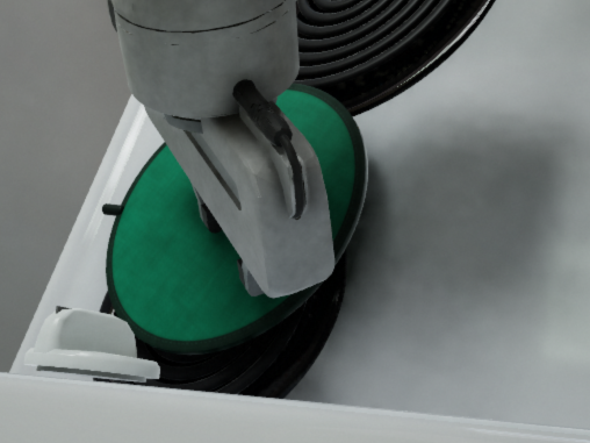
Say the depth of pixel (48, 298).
68.2 cm

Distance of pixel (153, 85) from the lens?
45.6 cm

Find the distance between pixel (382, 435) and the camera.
20.1 cm

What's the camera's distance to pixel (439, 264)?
53.0 cm

